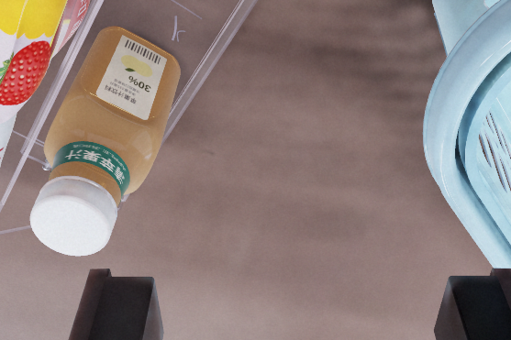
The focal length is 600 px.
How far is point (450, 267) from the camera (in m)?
0.540
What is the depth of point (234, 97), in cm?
42.9
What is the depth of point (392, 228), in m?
0.510
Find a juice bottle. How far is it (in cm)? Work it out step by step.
Position in the image: (94, 137)
Edges: (66, 94), (161, 141)
Apparent span = √((161 - 66)² + (141 - 94)²) = 106 px
Actual span ≈ 5.6 cm
Depth = focal length × actual span / apparent span = 600 × 5.6 / 106 = 31.7 cm
